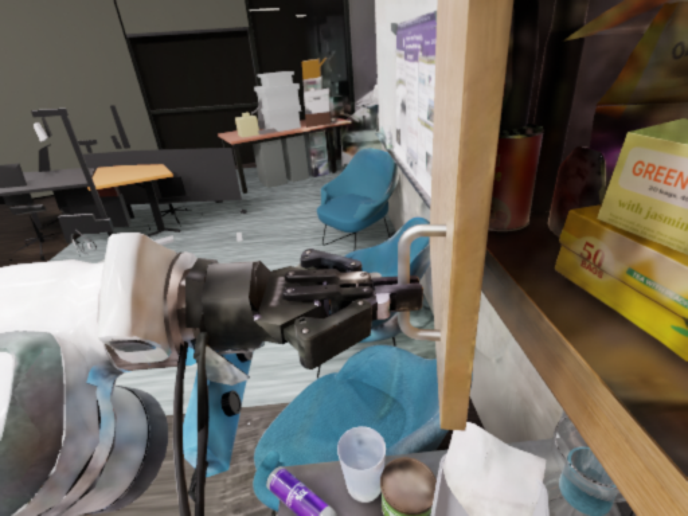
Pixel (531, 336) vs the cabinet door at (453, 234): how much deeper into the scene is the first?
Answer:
My estimate is 12.9 cm.
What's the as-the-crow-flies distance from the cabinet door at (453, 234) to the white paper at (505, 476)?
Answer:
Around 64.3 cm.
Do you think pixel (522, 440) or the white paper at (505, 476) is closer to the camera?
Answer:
The white paper at (505, 476) sits closer.
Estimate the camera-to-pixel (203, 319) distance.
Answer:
Depth: 27.4 cm.
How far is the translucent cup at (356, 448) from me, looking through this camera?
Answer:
Depth: 78.0 cm.
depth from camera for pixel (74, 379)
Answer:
Around 25.1 cm.
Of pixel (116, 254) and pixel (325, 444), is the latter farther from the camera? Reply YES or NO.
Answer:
YES
